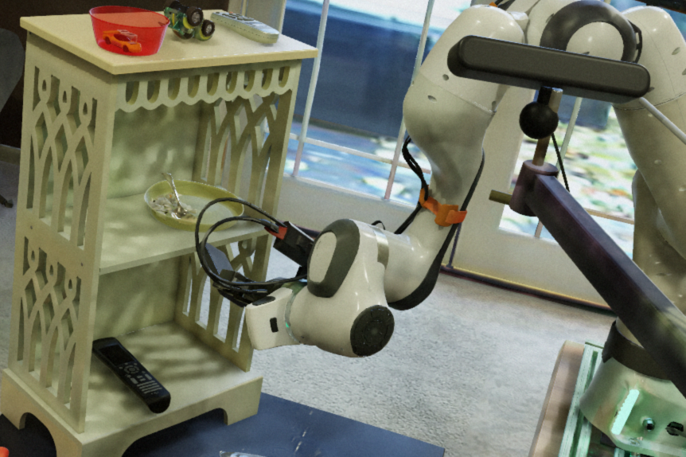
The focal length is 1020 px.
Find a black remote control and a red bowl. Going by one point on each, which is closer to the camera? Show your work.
Black remote control: at (103, 348), depth: about 193.6 cm
Red bowl: at (135, 40), depth: about 147.0 cm
Depths: 147.0 < 193.6
Closer to the camera: red bowl
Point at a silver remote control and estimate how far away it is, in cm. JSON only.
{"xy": [264, 33], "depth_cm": 166.8}
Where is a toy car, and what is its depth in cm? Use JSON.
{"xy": [186, 19], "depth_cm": 158.5}
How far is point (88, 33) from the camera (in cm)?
157.4
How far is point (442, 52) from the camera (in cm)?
125.0
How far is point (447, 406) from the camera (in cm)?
288.7
